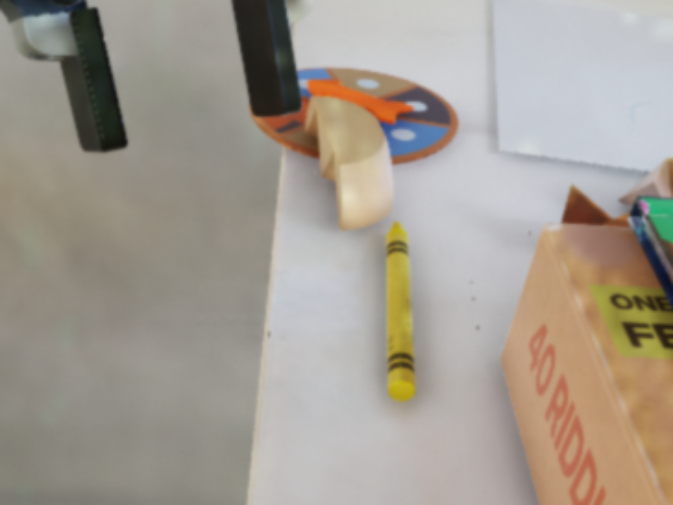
[request] Compared to the yellow crayon at x=394, y=298, how much farther from the lens is the point at x=394, y=37?
[A] 0.21 m
[B] 0.46 m
[C] 0.10 m
[D] 1.02 m
[reply] A
[request] I'd like to know the distance between the yellow crayon at x=394, y=298 and the point at x=193, y=428.
[A] 2.32 m
[B] 1.11 m
[reply] B
[request] Between the point at x=575, y=295 and the point at x=200, y=443, how much farther out is the latter?
[A] 1.14 m
[B] 0.65 m
[reply] A
[request] depth from camera for the point at x=193, y=428
[A] 1.33 m
[B] 2.36 m
[reply] A
[request] Tell me the distance between the camera and the point at x=17, y=444.
[A] 2.82 m
[B] 0.65 m
[C] 1.35 m
[reply] C
